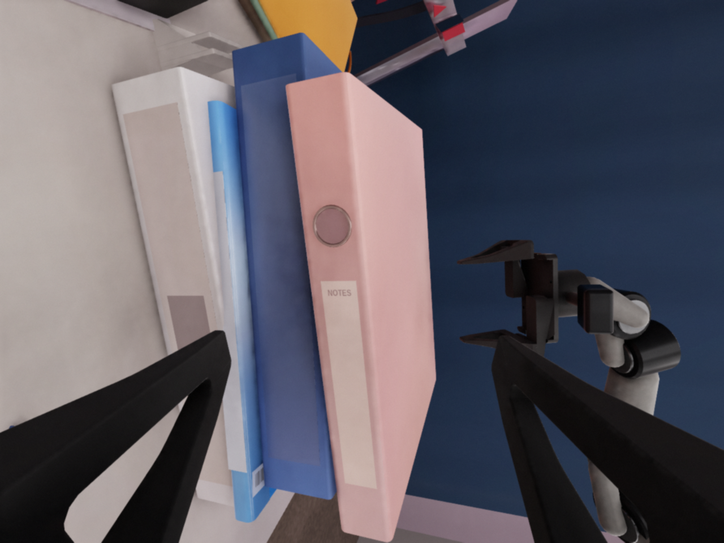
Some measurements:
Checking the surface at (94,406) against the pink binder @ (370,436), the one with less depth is the surface at (94,406).
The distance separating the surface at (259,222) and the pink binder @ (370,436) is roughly 16.8 cm.
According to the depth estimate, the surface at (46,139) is 21.1 cm from the camera.
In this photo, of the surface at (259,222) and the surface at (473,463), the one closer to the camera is the surface at (259,222).
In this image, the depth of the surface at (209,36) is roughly 26.6 cm.
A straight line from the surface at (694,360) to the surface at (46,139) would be 181.9 cm long.
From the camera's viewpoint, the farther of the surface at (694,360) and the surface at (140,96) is the surface at (694,360).
